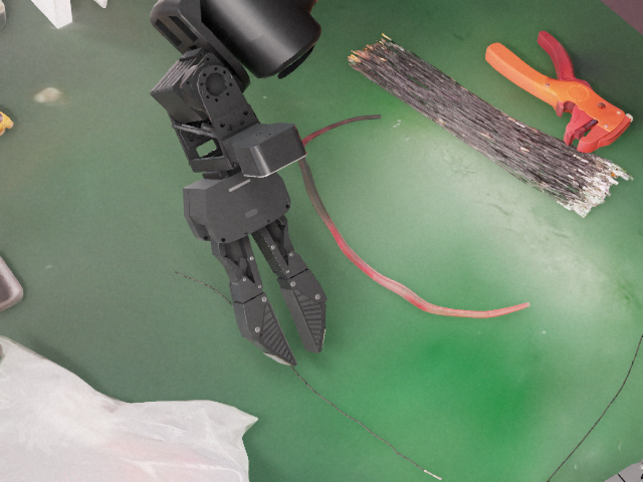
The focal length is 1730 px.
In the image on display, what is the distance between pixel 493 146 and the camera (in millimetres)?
1791

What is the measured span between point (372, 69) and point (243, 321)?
0.408 meters

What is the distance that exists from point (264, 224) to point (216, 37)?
17.0cm

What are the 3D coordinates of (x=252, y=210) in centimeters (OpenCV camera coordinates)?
(-6.1, -2.7, 153.2)

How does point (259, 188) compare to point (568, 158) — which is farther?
point (568, 158)

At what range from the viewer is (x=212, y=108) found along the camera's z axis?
4.892 ft

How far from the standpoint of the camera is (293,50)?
1542mm

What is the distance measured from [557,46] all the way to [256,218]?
0.495 m

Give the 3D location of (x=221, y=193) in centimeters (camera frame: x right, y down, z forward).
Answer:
(-8.8, -4.2, 151.9)

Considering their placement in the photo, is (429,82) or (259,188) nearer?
(259,188)

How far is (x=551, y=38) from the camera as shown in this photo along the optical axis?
1876 millimetres

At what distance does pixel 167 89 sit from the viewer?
1523 mm

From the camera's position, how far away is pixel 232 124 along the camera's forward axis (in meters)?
1.497

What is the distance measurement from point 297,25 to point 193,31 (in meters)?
0.098

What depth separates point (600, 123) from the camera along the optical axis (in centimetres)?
179.7

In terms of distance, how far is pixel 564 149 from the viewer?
179.4 cm
